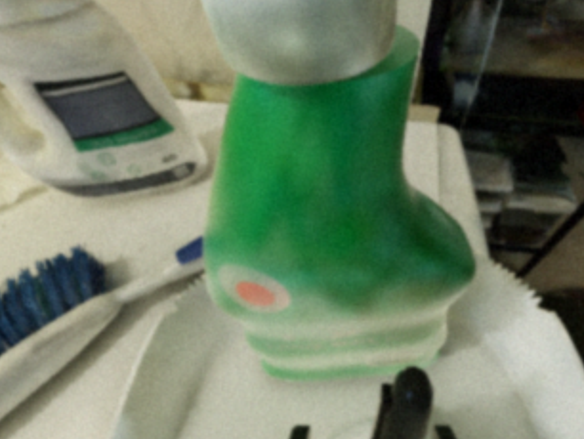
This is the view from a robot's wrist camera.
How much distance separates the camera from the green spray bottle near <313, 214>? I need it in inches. Approximately 2.7 in
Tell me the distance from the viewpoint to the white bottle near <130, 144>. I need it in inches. Approximately 11.4 in
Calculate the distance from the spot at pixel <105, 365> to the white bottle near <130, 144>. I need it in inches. Approximately 6.8 in
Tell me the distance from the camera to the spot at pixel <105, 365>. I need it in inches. Approximately 9.5 in
